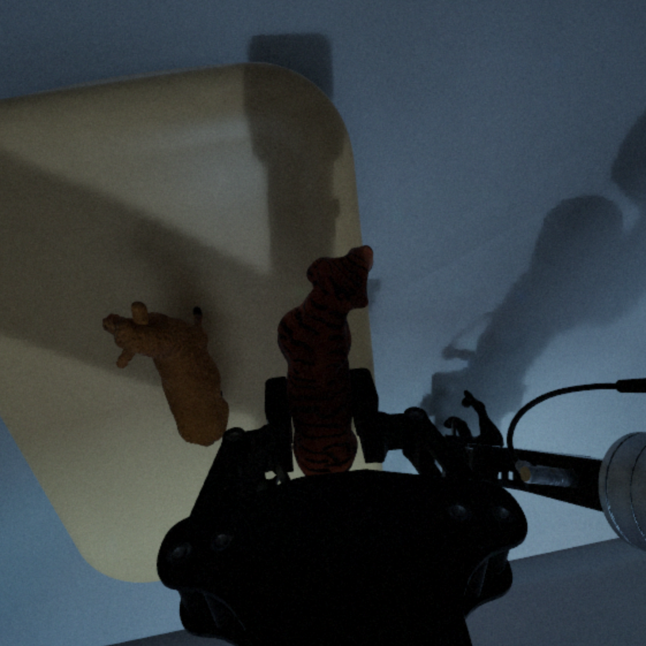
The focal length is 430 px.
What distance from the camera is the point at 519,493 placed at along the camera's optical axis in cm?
45.6

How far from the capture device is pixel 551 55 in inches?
11.37

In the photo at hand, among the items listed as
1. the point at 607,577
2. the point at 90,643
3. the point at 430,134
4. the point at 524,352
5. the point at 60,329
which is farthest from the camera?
the point at 607,577

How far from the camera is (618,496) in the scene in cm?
19.9

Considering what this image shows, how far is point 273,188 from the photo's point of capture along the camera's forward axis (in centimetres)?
21.9

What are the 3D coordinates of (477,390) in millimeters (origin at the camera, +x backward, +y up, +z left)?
(-392, -62, -139)

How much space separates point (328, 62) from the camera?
10.72 inches

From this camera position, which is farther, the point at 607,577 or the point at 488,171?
the point at 607,577

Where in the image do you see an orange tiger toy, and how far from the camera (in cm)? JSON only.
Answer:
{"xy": [319, 450], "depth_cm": 15.0}

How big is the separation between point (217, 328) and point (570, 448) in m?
0.385

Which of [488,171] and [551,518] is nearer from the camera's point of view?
[488,171]

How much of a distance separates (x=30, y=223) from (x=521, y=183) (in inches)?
12.23

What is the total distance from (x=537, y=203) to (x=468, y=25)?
129 millimetres

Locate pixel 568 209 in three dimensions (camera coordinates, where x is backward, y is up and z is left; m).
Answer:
(-0.333, 0.085, -0.184)

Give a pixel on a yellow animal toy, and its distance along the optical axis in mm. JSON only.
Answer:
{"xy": [200, 419], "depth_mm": 208}

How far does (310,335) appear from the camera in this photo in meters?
0.136

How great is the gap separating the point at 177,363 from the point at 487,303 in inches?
10.21

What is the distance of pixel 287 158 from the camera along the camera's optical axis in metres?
0.215

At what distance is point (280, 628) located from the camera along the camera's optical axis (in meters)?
0.087
